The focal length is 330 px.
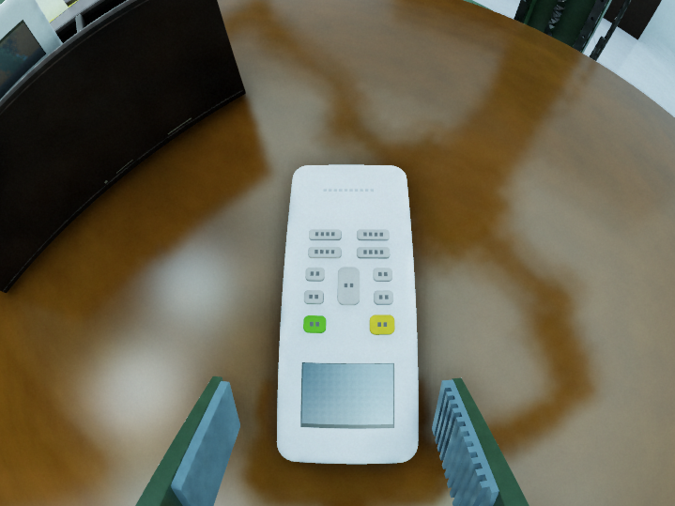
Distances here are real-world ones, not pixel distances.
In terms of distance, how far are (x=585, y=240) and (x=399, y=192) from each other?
0.381 feet

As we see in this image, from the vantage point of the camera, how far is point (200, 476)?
69 millimetres

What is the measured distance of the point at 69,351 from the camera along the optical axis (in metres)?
0.14

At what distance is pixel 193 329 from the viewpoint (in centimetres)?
14.3

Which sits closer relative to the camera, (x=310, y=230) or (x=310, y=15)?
(x=310, y=230)

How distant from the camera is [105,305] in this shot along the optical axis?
148 millimetres

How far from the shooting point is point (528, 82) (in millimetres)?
200

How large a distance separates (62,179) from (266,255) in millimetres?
138

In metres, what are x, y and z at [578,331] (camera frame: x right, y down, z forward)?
(0.124, 0.040, 0.133)

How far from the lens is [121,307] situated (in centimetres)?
14.8

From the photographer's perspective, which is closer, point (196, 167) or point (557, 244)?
point (557, 244)

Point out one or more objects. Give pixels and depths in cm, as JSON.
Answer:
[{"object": "white remote control", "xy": [331, 299], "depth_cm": 13.0}]

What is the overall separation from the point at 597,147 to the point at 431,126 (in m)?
0.13

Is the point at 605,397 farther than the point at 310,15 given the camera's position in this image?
No

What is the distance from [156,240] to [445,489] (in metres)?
0.19

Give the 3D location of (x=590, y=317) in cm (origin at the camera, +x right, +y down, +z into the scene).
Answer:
(13.4, 3.4, 13.5)

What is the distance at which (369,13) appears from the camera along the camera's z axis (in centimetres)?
23.6

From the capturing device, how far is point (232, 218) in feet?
0.54
